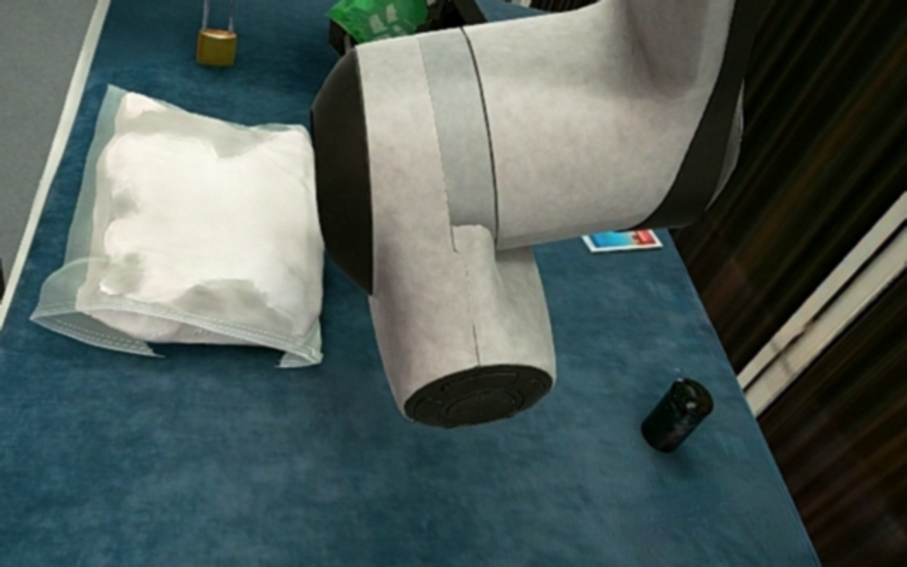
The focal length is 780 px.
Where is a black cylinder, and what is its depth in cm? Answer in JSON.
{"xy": [665, 435], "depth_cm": 62.4}
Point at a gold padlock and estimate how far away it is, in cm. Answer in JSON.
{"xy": [217, 48], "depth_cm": 81.0}
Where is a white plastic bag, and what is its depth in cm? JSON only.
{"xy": [87, 265], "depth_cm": 55.3}
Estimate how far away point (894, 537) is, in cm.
80.8
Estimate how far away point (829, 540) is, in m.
0.876
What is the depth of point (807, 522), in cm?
89.8
